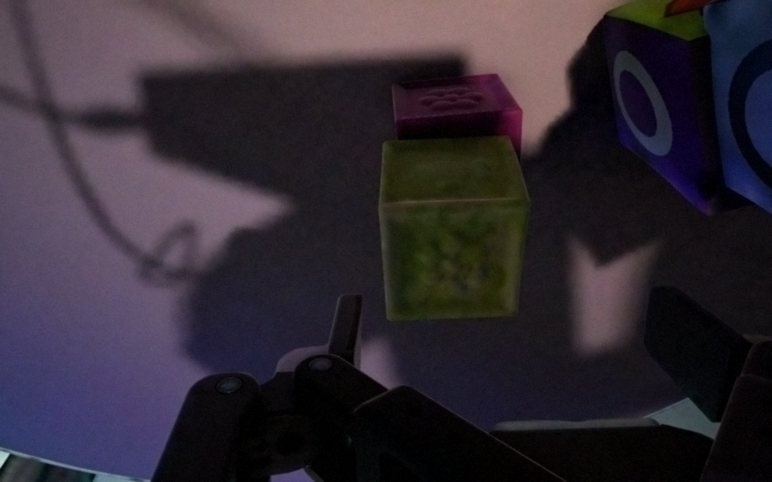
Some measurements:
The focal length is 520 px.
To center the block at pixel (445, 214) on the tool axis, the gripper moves 1.5 centimetres left and 2.3 centimetres up.
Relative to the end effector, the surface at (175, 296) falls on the left.
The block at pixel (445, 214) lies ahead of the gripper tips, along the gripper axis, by 2.1 centimetres.
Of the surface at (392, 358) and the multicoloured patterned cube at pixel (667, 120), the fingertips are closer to the multicoloured patterned cube at pixel (667, 120).
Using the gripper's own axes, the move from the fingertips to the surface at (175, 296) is 17.3 centimetres left, 7.1 centimetres down and 15.6 centimetres forward.
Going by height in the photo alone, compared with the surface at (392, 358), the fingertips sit higher.
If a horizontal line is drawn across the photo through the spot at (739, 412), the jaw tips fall above it.
